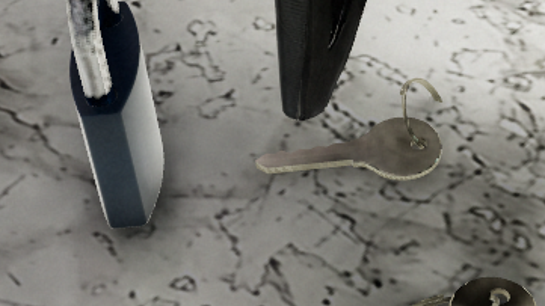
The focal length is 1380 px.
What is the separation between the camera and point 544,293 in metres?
0.282

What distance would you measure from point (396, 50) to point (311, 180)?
48 mm

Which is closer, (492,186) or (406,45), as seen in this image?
(492,186)

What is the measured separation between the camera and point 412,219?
300mm

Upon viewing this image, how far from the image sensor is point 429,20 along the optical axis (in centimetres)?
34.8

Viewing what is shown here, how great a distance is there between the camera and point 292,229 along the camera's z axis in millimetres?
302

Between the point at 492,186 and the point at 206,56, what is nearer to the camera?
the point at 492,186

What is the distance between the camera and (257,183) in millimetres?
313

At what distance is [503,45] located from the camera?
338mm

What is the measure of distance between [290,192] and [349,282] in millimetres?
30

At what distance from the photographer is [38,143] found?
329 millimetres

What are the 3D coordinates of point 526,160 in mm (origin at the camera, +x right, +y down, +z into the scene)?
(57, 2, 310)

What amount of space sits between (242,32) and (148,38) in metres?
0.024

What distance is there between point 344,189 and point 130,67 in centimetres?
5.6

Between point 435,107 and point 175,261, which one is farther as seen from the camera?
point 435,107

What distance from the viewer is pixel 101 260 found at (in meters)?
0.301

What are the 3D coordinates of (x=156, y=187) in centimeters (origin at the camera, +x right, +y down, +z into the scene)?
(-2.6, 0.8, 31.0)
